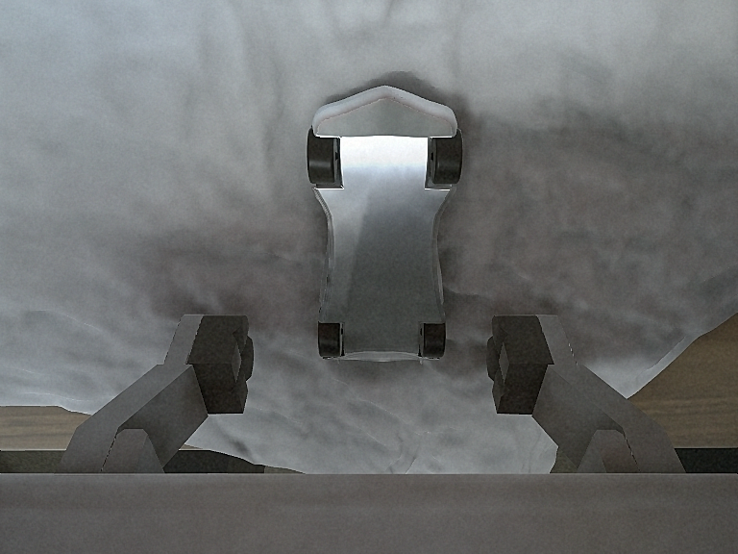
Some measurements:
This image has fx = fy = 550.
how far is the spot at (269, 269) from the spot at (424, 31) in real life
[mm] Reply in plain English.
Between the spot at (424, 31) and the spot at (269, 269), the distance is 67mm.
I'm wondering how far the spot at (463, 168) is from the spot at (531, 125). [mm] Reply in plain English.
The straight-line distance between the spot at (531, 125) and the spot at (463, 168) is 16mm.
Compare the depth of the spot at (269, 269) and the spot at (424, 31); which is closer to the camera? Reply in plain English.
In this photo, of the spot at (269, 269) and the spot at (424, 31), the one closer to the camera is the spot at (424, 31).
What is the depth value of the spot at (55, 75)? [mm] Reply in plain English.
Measured from the camera, the spot at (55, 75) is 104mm away.
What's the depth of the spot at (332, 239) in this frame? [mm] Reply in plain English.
The camera's distance to the spot at (332, 239) comes out to 116mm.
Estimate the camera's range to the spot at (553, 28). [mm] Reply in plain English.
The estimated depth of the spot at (553, 28) from the camera is 102mm.
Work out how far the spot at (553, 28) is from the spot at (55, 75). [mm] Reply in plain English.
The actual distance between the spot at (553, 28) and the spot at (55, 75) is close to 95mm.
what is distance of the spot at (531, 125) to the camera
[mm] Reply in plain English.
Judging by eye, the spot at (531, 125) is 114mm from the camera.
